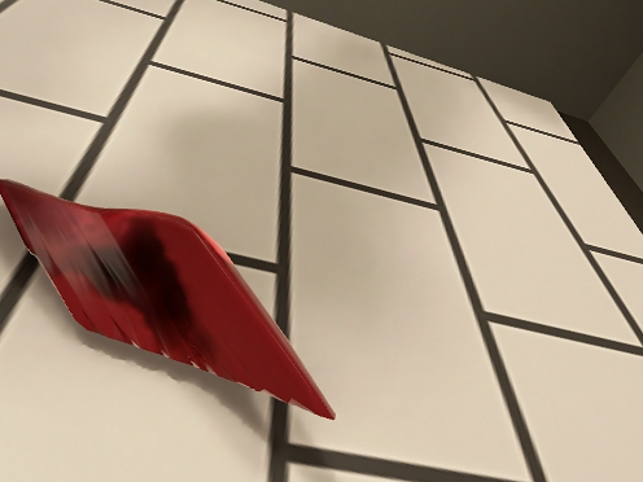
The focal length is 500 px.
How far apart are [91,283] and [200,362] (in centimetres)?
3.2

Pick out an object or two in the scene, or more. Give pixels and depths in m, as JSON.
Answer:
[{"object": "red curved sheet", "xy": [182, 289], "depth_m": 0.112}]

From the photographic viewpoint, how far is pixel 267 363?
0.100m

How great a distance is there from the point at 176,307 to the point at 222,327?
1.4 centimetres

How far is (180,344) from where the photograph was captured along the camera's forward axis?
0.362ft

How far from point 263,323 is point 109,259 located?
0.044 meters

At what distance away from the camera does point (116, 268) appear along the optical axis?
0.115 meters

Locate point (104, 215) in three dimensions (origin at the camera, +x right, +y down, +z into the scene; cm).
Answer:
(-5.5, -0.6, 12.2)

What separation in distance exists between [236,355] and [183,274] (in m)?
0.023

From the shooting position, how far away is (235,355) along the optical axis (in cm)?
10.5

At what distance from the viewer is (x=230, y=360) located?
105mm

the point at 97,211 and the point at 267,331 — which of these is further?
the point at 97,211

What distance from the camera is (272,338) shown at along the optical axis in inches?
3.95

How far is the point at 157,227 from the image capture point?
116mm

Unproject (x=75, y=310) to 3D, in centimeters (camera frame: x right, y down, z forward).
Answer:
(-5.5, 1.6, 10.8)

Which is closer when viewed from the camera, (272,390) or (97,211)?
(272,390)

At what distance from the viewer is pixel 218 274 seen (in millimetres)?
107
